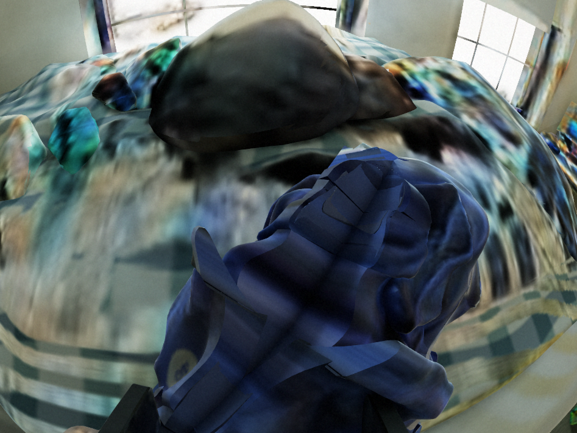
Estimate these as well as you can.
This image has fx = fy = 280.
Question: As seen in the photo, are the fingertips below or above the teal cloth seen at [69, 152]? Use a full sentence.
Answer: The fingertips appear below the teal cloth seen at [69, 152] in the photo.

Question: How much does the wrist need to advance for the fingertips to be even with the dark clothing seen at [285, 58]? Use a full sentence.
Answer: Along where the gripper points, the separation between its tips and the dark clothing is 29.0 cm.

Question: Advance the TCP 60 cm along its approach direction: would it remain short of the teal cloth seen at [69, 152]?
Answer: no

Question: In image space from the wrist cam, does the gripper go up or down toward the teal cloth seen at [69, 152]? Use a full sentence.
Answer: Going by the hand-eye camera, the hand must shift toward the teal cloth seen at [69, 152] up.

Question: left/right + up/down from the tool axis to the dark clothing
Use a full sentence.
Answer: Relative to where the gripper currently aims, the dark clothing lies 3.4 cm to the right and 30.5 cm up.

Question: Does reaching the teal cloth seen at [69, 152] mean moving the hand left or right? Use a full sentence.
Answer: The teal cloth seen at [69, 152] lies to the gripper's left.

